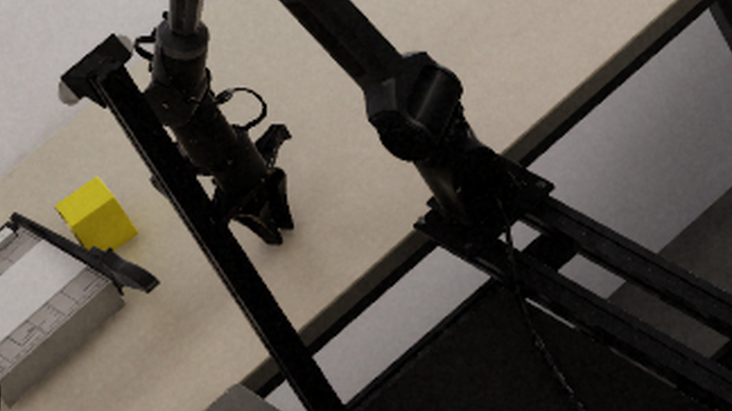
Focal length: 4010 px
Tell me how far into the scene the spot at pixel (351, 190) sits, measured from the camera.
a: 445 centimeters
b: 238 centimeters
a
Range to the yellow cube located at (96, 226)?
a: 924 centimeters
b: 3800 centimeters
c: 455 centimeters
d: 1874 centimeters
c
I'd like the distance from the camera to the spot at pixel (297, 62).
a: 470 centimeters
b: 698 centimeters
a
Please give distance of the white paper located at (5, 292) from the grey paper cutter located at (44, 339).
a: 20 centimeters
b: 13 centimeters
c: 52 centimeters
d: 32 centimeters
b
Tell me the distance from the viewpoint to the grey paper cutter located at (44, 339).
a: 444 centimeters
b: 149 centimeters
c: 86 centimeters
d: 257 centimeters
a
Q: distance between the yellow cube located at (96, 226) and the spot at pixel (297, 342)?
a: 53 centimeters
b: 92 centimeters
c: 30 centimeters
a
Checking: how far is the white paper located at (5, 292) from my camera right now?
a: 770 centimeters
b: 454 centimeters
b
What's the distance from my viewpoint to the spot at pixel (233, 269)?
a: 275 centimeters
b: 188 centimeters
c: 591 centimeters
d: 403 centimeters
d
